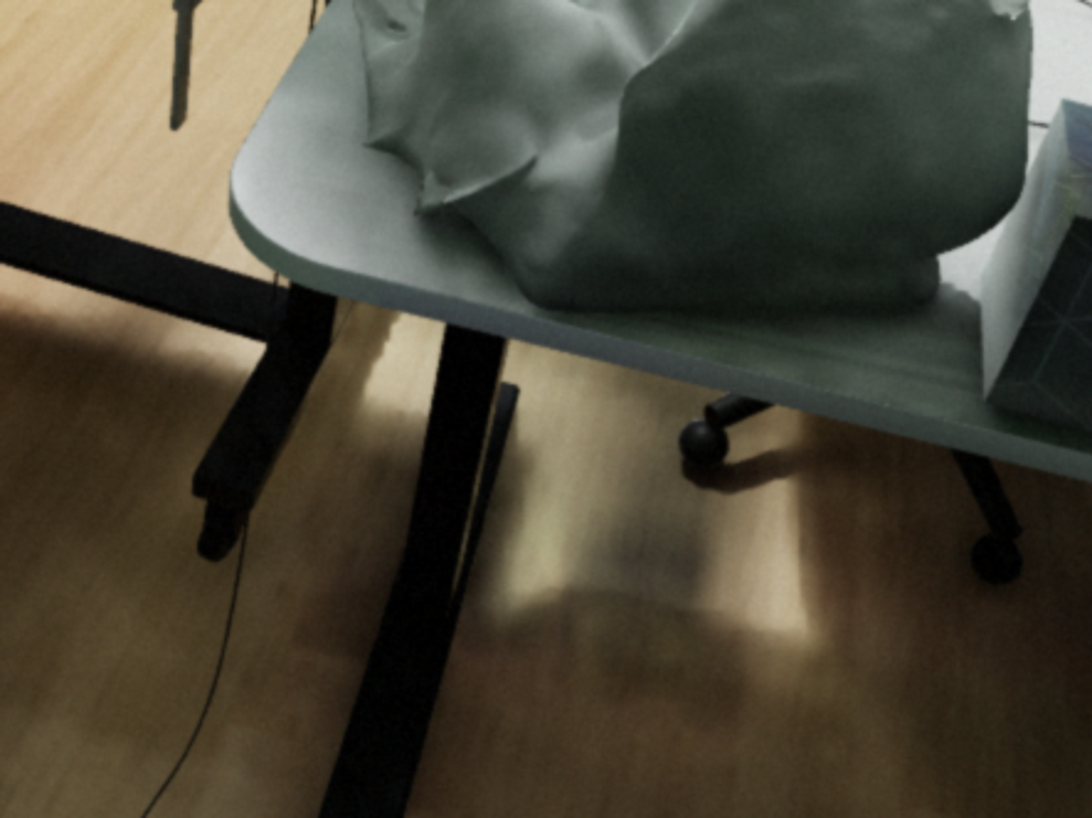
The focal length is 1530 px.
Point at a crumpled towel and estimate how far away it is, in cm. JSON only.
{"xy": [738, 141], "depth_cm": 77.5}
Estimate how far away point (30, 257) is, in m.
1.614
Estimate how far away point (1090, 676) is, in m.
1.597
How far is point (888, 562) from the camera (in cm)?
166.6
